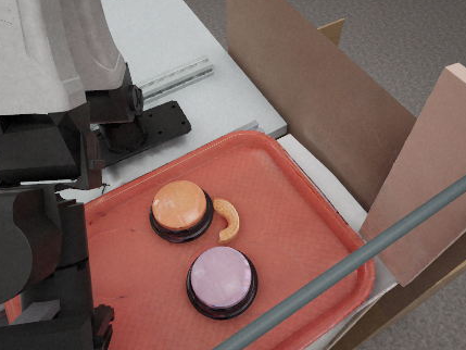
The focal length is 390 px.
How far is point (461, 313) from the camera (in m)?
1.160
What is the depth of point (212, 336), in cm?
45.3
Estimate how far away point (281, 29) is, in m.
0.573
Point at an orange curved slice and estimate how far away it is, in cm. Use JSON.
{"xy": [228, 236], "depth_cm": 51.1}
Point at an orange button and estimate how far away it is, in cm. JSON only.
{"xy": [168, 210], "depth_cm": 50.6}
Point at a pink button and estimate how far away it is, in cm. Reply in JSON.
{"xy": [208, 283], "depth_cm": 45.0}
